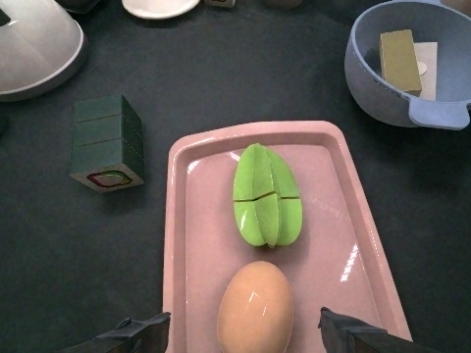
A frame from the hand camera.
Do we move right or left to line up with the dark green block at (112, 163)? left
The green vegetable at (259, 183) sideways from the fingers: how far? 0.7 centimetres to the right
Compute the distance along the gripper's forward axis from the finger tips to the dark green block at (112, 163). 6.4 centimetres
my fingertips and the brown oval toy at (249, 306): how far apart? 1.9 centimetres
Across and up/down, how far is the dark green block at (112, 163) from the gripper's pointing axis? 9.5 centimetres to the left / 6.6 centimetres up
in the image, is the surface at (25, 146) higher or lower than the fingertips higher
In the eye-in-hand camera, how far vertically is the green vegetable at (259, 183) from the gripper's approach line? 5.3 centimetres up
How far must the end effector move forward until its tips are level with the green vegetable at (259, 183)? 5.5 centimetres
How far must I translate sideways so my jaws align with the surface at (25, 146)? 20.5 centimetres to the left
